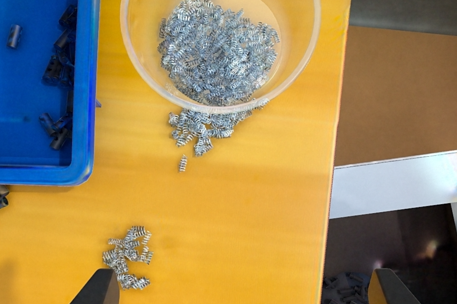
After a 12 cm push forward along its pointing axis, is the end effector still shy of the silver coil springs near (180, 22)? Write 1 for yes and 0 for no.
1
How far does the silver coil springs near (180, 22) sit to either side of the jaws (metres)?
0.05 m to the left
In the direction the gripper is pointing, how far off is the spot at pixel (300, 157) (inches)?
About 9 in
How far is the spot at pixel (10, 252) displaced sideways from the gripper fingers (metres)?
0.18 m to the left
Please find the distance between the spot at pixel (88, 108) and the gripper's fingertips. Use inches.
About 10 in
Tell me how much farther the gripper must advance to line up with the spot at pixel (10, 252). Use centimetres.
About 19 cm
